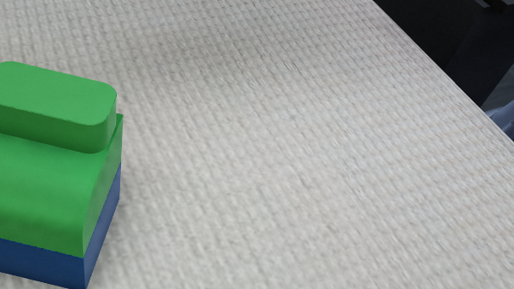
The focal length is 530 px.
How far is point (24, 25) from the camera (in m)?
0.416
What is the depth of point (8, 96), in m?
0.236
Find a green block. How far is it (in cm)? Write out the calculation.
Pixel: (11, 192)
Opposite edges: (17, 241), (58, 71)
Apparent size = sqrt((58 - 17)^2 + (241 - 71)^2) = 175 px
True size: about 8.2 cm
Depth = focal length * true size / apparent size = 530 * 8.2 / 175 = 24.8 cm
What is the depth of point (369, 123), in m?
0.398
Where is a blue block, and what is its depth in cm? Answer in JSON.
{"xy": [34, 268], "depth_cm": 26.8}
